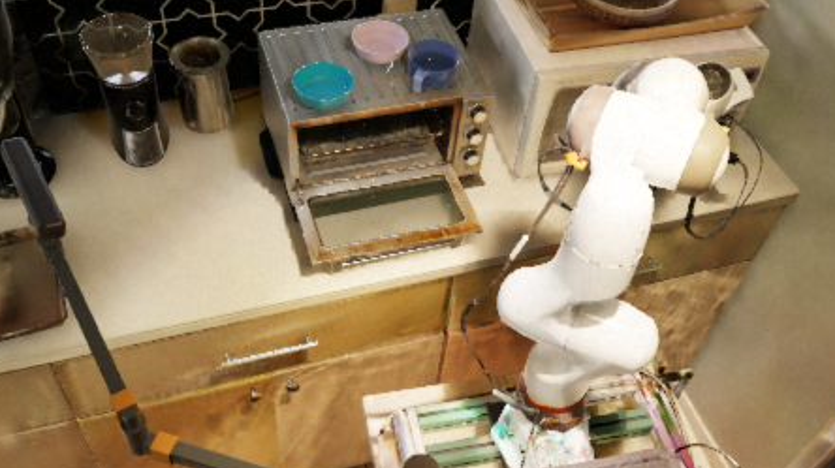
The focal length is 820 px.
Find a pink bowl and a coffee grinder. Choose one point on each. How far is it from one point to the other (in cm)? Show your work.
Pink bowl: pixel (384, 47), depth ≈ 170.0 cm
Coffee grinder: pixel (147, 145), depth ≈ 174.1 cm
Offset across the image ≈ 54.4 cm
Depth offset = 174.1 - 170.0 = 4.1 cm
Straight-line distance = sqrt(offset across the image^2 + depth offset^2) = sqrt(54.4^2 + 4.1^2) = 54.6 cm
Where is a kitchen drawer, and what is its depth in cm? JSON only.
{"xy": [320, 327], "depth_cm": 168.2}
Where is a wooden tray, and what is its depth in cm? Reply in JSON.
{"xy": [550, 8], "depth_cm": 175.0}
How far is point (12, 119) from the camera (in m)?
1.613
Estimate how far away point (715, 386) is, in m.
2.343
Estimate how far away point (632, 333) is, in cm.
122.7
